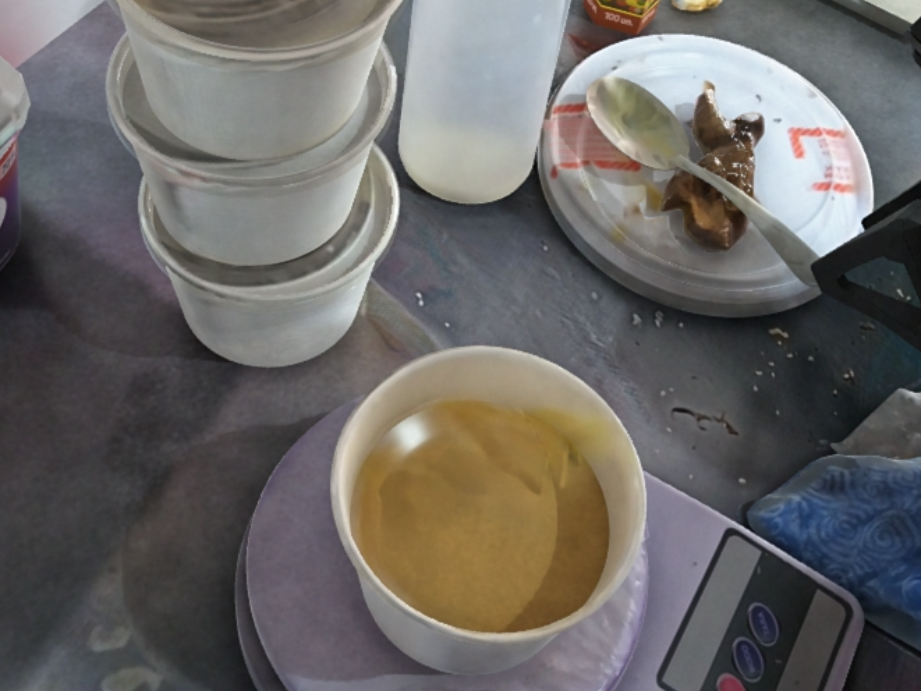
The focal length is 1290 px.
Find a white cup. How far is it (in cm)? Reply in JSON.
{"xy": [484, 541], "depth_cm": 43.5}
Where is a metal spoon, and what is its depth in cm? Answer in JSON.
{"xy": [620, 106], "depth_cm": 63.9}
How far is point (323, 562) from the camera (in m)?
0.457
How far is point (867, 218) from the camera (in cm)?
56.9
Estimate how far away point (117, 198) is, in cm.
59.1
